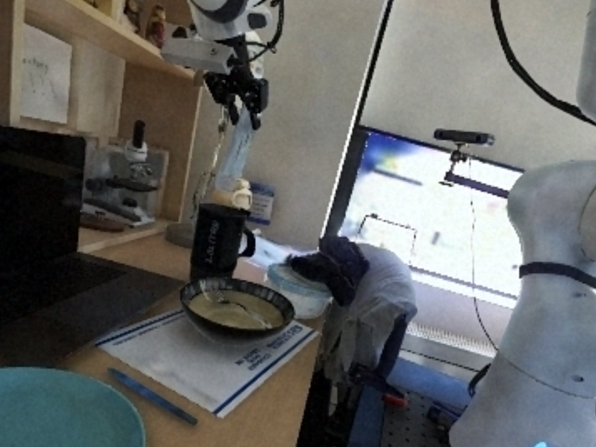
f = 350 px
please estimate depth for the black mug at pixel (224,246)
I need it in inches. 30.3
please estimate depth for the point at (244,324)
I need it in inches. 25.3
please estimate depth for the microscope at pixel (101,180)
I need it in inches. 41.3
please estimate depth for the white mail envelope at pixel (216,384)
I need it in inches. 18.7
